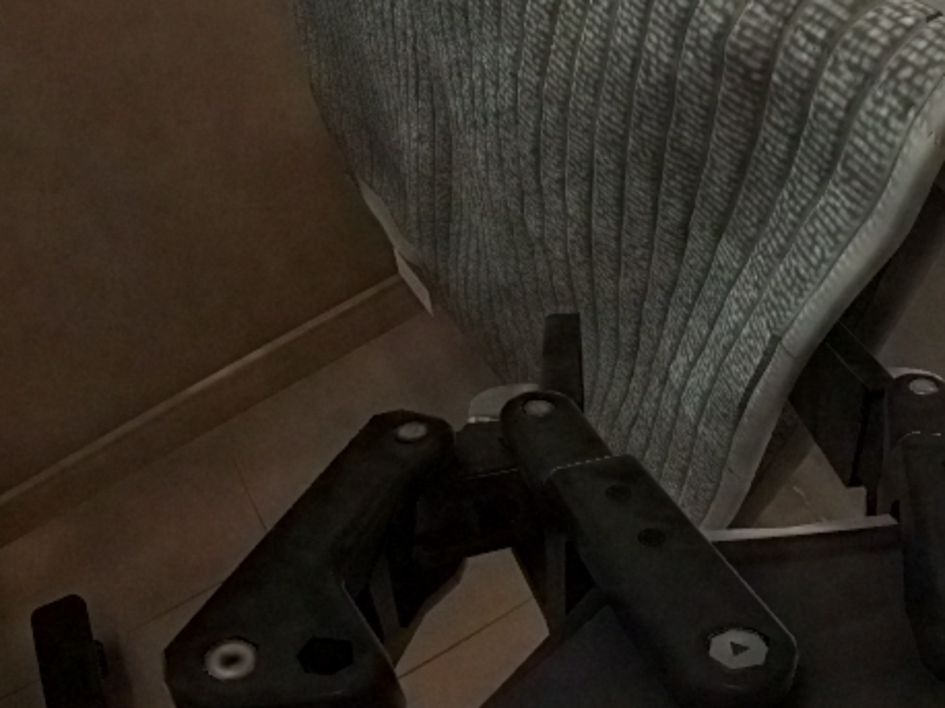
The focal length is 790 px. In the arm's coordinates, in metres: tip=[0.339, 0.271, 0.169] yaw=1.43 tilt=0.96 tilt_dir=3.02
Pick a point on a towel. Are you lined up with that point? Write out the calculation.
Towel: pixel (708, 234)
Where the gripper would land, going straight down: (633, 565)
Error right in the image ~ 0.006 m
Error up in the image ~ 0.020 m
Image right, in the arm's axes = (cos(yaw), sin(yaw)) = (cos(1.43), sin(1.43)) = (0.140, 0.990)
Image up, in the arm's axes = (-sin(yaw), cos(yaw)) = (-0.990, 0.140)
Move = error right * image right + error up * image up = 0.006 * (0.140, 0.990) + 0.020 * (-0.990, 0.140) = (-0.019, 0.009) m
New position = tip + move = (0.339, 0.271) + (-0.019, 0.009) = (0.320, 0.280) m
Distance to move = sqrt((-0.019)**2 + 0.009**2) = 0.021 m
Lined up (within 0.02 m)? 0.021 >= 0.02, so no
